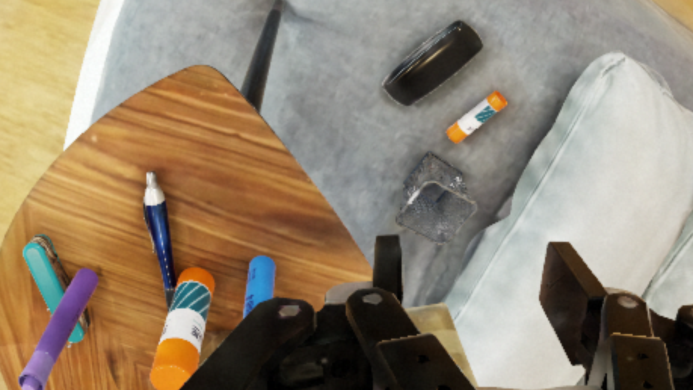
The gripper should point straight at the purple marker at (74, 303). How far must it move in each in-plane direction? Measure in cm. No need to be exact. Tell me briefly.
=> 24cm left and 9cm down.
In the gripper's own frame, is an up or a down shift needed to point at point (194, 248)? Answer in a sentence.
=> In the end effector's frame, the vertical direction toward point (194, 248) is down.
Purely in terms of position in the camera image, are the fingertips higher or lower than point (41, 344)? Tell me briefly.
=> In the camera image, the fingertips appear higher than point (41, 344).
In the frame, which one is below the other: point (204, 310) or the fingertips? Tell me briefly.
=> In the frame, point (204, 310) is below the fingertips.
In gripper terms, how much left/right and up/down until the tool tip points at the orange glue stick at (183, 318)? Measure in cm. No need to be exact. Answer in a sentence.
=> Move 15cm left and 10cm down.
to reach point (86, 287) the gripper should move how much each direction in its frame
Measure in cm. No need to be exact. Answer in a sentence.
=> Move the gripper 24cm left, 9cm down and 16cm forward.
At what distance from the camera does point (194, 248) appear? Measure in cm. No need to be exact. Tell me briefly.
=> Close to 37cm.
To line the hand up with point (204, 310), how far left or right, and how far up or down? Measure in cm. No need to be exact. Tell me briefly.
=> Roughly 15cm left and 11cm down.
